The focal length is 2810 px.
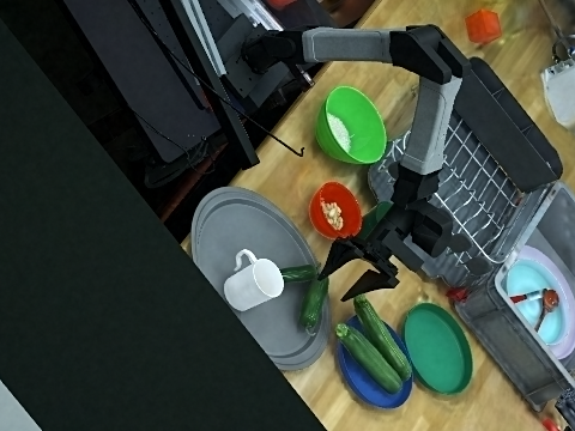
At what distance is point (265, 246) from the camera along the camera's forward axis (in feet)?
16.735

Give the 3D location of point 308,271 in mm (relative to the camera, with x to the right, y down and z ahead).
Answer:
(38, 101, 5106)

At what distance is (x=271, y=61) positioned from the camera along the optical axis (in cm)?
514.2

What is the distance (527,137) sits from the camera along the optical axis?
5.599 meters

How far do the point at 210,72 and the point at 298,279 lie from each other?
0.704 meters

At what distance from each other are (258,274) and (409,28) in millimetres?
514

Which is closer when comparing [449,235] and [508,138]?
[449,235]

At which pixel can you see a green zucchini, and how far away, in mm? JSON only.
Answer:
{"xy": [369, 359], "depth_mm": 5115}

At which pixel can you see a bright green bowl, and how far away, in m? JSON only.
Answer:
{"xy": [373, 128], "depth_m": 5.378}

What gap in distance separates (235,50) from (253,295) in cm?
50.5

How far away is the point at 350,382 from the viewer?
16.739 ft

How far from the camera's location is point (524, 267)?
561.8cm

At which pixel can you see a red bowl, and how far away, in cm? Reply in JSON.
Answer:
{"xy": [333, 189], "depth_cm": 524.3}

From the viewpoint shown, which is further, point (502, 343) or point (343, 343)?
point (502, 343)

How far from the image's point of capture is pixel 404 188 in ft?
16.416

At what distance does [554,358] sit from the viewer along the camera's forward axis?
5.384m

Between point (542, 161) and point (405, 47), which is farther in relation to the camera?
point (542, 161)

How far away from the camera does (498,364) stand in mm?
5444

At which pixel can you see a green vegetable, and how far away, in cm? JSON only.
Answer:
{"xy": [310, 299], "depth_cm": 508.3}

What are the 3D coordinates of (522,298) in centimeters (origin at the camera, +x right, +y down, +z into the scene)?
(46.4, 16.4, 553.5)

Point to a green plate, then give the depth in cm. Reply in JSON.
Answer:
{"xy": [429, 359], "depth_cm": 530.6}

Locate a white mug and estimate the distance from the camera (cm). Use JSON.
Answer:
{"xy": [267, 277], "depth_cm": 498.7}

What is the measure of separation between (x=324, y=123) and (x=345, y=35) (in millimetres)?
291
